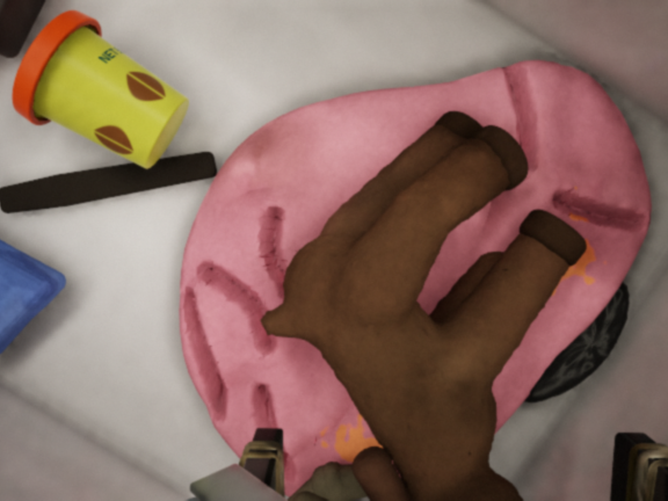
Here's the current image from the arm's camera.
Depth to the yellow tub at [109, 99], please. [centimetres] Approx. 23.1 cm.
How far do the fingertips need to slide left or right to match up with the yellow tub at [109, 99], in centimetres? Left 12.0 cm.
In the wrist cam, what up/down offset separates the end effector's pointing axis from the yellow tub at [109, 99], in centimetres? Up 10.6 cm.
